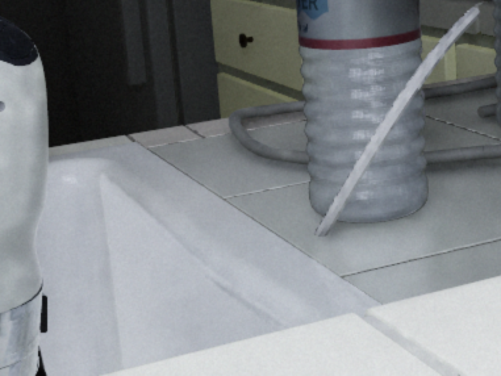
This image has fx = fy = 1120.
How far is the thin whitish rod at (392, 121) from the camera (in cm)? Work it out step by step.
Physical size: about 14.4 cm
Opposite edges: (314, 235), (472, 6)
Apparent size = sqrt((472 - 314)^2 + (235 - 6)^2) = 278 px
Depth = focal length * physical size / apparent size = 1120 * 14.4 / 278 = 58.0 cm
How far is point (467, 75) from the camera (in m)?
1.473
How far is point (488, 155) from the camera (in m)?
0.671
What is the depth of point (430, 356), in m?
0.214
